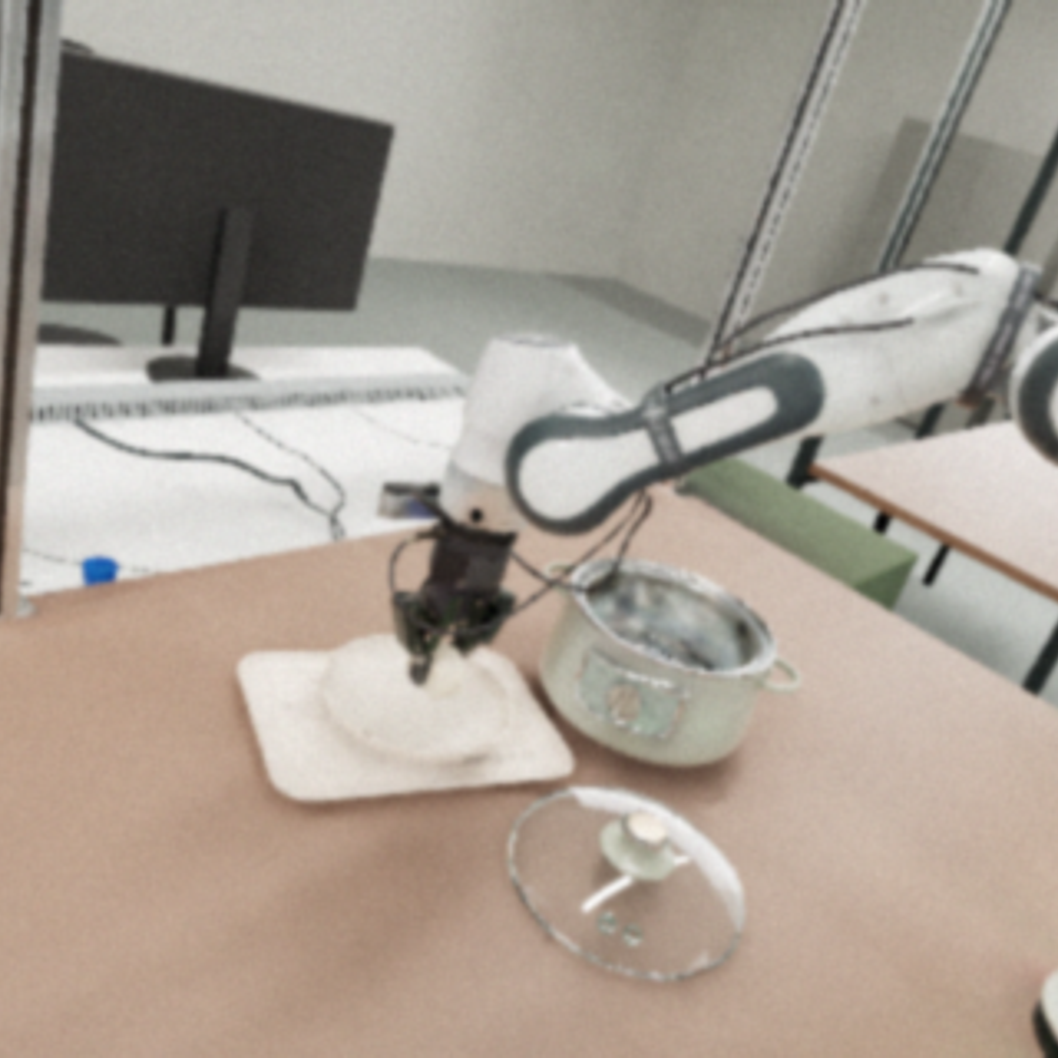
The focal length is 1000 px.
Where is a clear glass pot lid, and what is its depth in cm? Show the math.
Position in the image: (596, 861)
Edges: (513, 825), (740, 938)
Size in pixels = sqrt((740 - 513)**2 + (938 - 825)**2) = 254 px
True size ~ 22.3 cm
Distance = focal length * true size / size in pixels = 1000 * 22.3 / 254 = 87.8 cm
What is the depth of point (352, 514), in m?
1.449
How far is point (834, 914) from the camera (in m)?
0.958
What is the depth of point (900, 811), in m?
1.151
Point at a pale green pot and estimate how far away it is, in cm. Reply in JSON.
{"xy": [656, 702], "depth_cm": 101.7}
